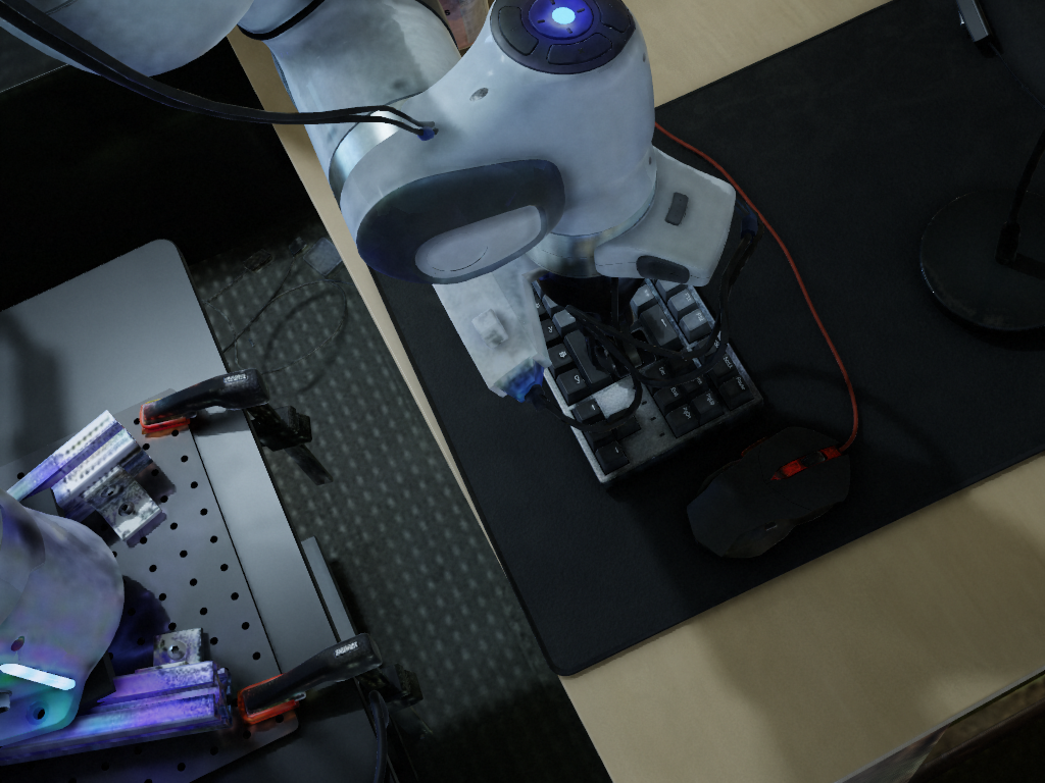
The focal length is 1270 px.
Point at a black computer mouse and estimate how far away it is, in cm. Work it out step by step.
Location: (754, 509)
Endpoints: (695, 539), (837, 446)
Span in the image = sqrt((837 - 695)^2 + (539 - 446)^2) = 170 px
Actual span: about 12.1 cm
Depth = focal length * actual span / span in the image = 1270 * 12.1 / 170 = 90.4 cm
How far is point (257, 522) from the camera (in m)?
0.985
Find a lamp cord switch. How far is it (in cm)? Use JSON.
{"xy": [967, 13], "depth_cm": 103.2}
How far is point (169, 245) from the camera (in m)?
1.113
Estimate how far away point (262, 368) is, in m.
1.916
